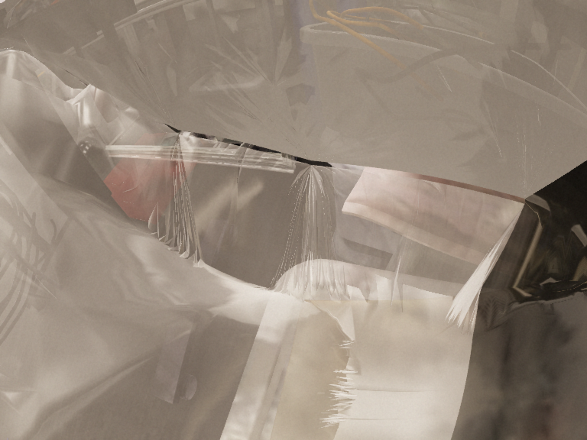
Operator: Distance of pixel (319, 163) from the lens (millimeters)? Reply in plain English.
Robot: Roughly 1067 millimetres from the viewpoint.
Operator: Is the separation between pixel (273, 151) and the camera under 800 millimetres? Return a boolean.
Robot: false
Operator: i need the depth for pixel (392, 172)
Give it in millimeters. Reply in plain English.
Robot: 194 millimetres.
Operator: Say the depth of pixel (85, 84). Give it in millimeters. Reply in plain English.
Robot: Its depth is about 106 millimetres.
Operator: How much distance separates the camera from pixel (413, 175) (millimeters)? Reply in plain English.
Robot: Depth: 190 millimetres.
Operator: Is the camera more than 290 millimetres away from pixel (394, 172)? Return a boolean.
Robot: false
Operator: Estimate, in the real 3D scene, the distance from pixel (273, 151) to pixel (85, 84). Give it in millimeters. Reply in plain English.
Robot: 1048 millimetres
